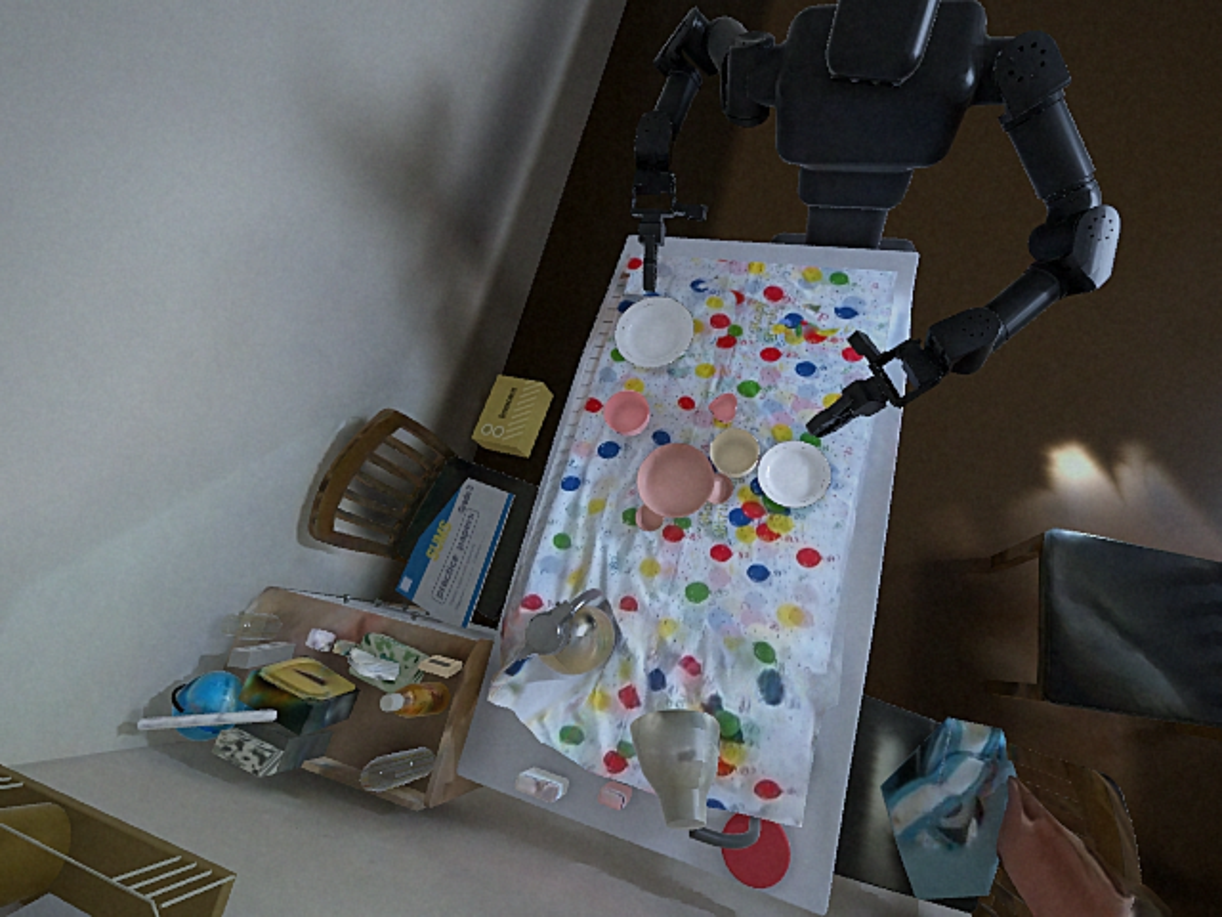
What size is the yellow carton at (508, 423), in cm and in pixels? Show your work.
Real size ≈ 28.8 cm
Edge pixels: (498, 450), (526, 380)
Apparent size = sqrt((526 - 498)^2 + (450 - 380)^2) = 75 px
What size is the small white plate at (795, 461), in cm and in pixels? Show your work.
Real size ≈ 15.0 cm
Edge pixels: (758, 474), (830, 474)
Apparent size = 830 - 758 = 72 px
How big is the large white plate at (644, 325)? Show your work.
Real size ≈ 19.8 cm
Edge pixels: (618, 349), (691, 313)
Apparent size = sqrt((691 - 618)^2 + (349 - 313)^2) = 81 px
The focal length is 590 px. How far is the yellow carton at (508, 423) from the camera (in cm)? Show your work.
Distance from the camera = focal length * real size / apparent size = 590 * 28.8 / 75 = 226.6 cm
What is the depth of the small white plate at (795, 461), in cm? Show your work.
Distance from the camera = focal length * real size / apparent size = 590 * 15.0 / 72 = 122.9 cm
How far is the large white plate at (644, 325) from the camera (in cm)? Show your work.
Distance from the camera = focal length * real size / apparent size = 590 * 19.8 / 81 = 144.2 cm
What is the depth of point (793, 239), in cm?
202.8
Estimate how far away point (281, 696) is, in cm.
122.8
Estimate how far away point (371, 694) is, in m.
1.334
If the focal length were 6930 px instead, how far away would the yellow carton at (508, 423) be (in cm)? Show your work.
Distance from the camera = focal length * real size / apparent size = 6930 * 28.8 / 75 = 2661.1 cm
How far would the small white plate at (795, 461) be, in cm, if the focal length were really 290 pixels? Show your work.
Distance from the camera = focal length * real size / apparent size = 290 * 15.0 / 72 = 60.4 cm
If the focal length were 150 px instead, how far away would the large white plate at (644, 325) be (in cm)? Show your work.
Distance from the camera = focal length * real size / apparent size = 150 * 19.8 / 81 = 36.7 cm
